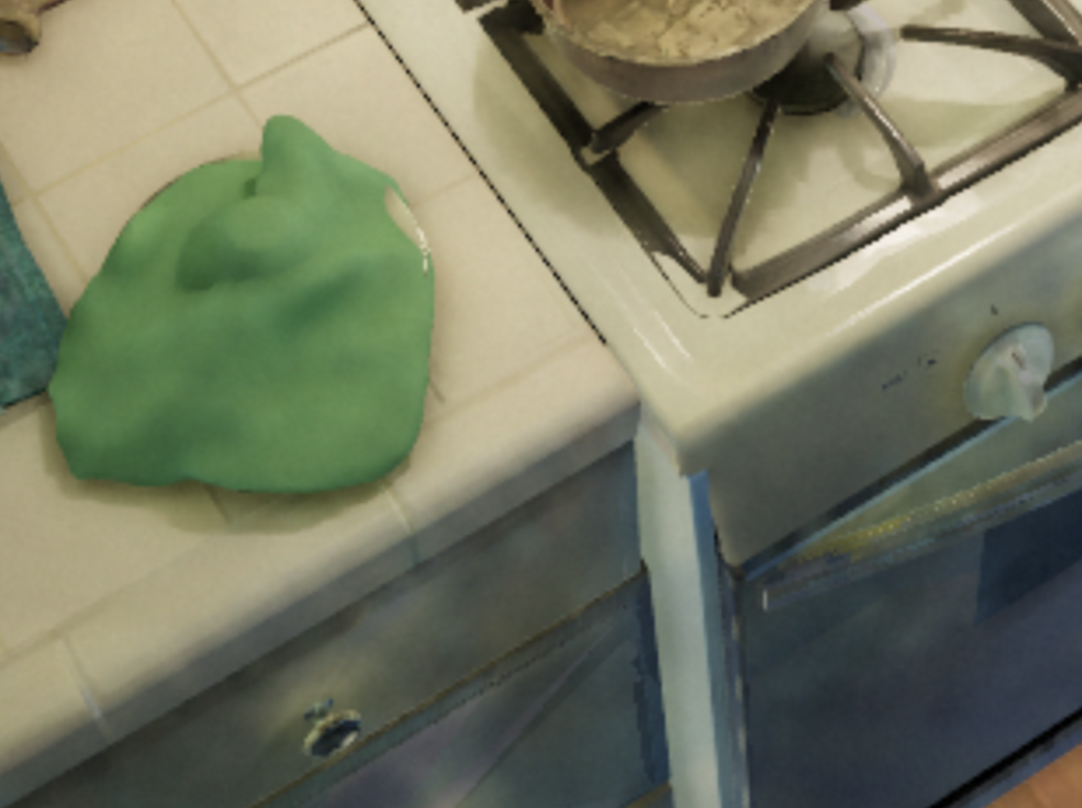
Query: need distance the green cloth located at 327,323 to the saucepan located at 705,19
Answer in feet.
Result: 0.8
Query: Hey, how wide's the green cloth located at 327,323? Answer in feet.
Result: 0.5
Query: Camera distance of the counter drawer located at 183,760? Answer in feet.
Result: 4.2
